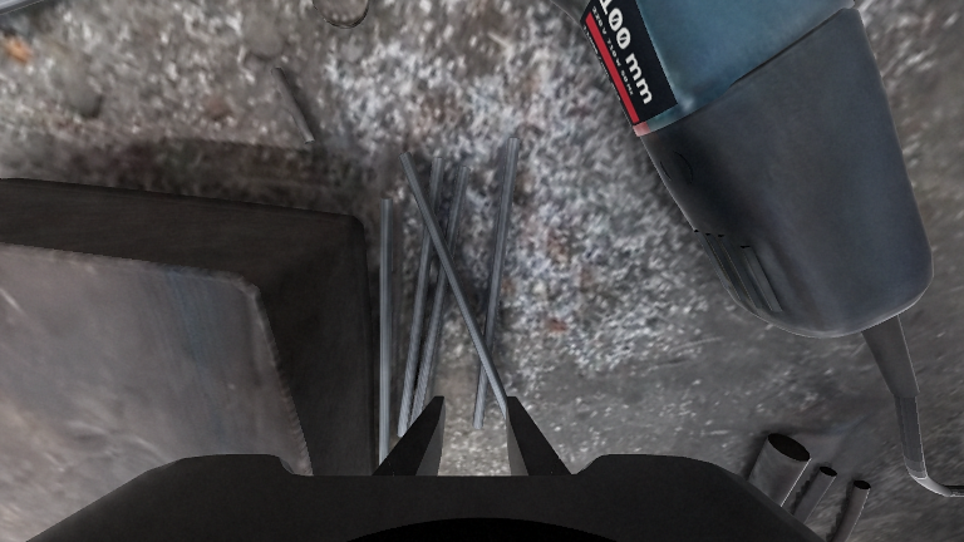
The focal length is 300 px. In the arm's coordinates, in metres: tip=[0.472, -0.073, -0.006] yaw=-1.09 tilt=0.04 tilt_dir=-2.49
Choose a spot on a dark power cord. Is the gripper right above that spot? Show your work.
Dark power cord: at (906, 432)
Spot straight below the gripper: (476, 343)
Offset right in the image ≈ 0.194 m
Offset up in the image ≈ -0.019 m
Image right, in the arm's axes = (cos(yaw), sin(yaw)) = (cos(-1.09), sin(-1.09)) = (0.462, -0.887)
Image up, in the arm's axes = (-sin(yaw), cos(yaw)) = (0.887, 0.462)
Move = offset right * image right + offset up * image up = 0.194 * (0.462, -0.887) + (-0.019) * (0.887, 0.462) = (0.073, -0.181) m
Goal = tip + move = (0.472, -0.073) + (0.073, -0.181) = (0.545, -0.254) m
Distance to move = sqrt(0.073^2 + (-0.181)^2) = 0.195 m
Lined up (within 0.02 m)? 0.195 >= 0.02, so no
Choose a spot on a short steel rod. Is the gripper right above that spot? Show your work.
Short steel rod: at (512, 147)
Spot straight below the gripper: (476, 343)
Offset right in the image ≈ 0.017 m
Offset up in the image ≈ 0.099 m
Image right, in the arm's axes = (cos(yaw), sin(yaw)) = (cos(-1.09), sin(-1.09)) = (0.462, -0.887)
Image up, in the arm's axes = (-sin(yaw), cos(yaw)) = (0.887, 0.462)
Move = offset right * image right + offset up * image up = 0.017 * (0.462, -0.887) + 0.099 * (0.887, 0.462) = (0.096, 0.031) m
Goal = tip + move = (0.472, -0.073) + (0.096, 0.031) = (0.568, -0.042) m
Distance to move = sqrt(0.096^2 + 0.031^2) = 0.101 m
Lined up (within 0.02 m)? 0.101 >= 0.02, so no
